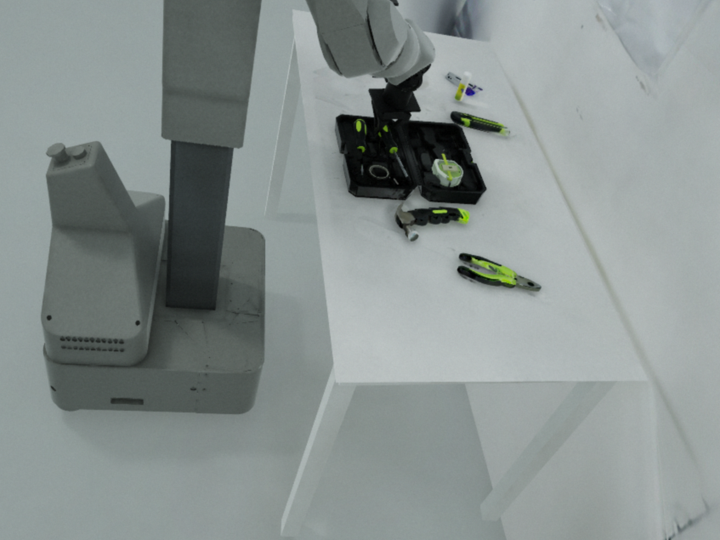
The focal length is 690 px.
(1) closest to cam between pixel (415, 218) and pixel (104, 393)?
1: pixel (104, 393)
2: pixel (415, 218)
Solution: 2: pixel (415, 218)
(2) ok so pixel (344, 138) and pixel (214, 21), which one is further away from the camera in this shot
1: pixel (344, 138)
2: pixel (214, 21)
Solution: 1: pixel (344, 138)
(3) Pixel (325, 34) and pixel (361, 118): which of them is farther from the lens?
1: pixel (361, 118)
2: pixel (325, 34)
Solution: 1: pixel (361, 118)
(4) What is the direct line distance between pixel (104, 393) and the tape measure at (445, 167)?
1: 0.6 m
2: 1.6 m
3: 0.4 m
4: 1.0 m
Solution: 4: 1.0 m
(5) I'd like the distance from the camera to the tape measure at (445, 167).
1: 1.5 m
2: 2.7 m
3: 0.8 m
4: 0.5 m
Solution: 1: 1.5 m
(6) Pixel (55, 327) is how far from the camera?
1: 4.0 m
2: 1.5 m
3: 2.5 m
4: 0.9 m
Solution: 2: 1.5 m
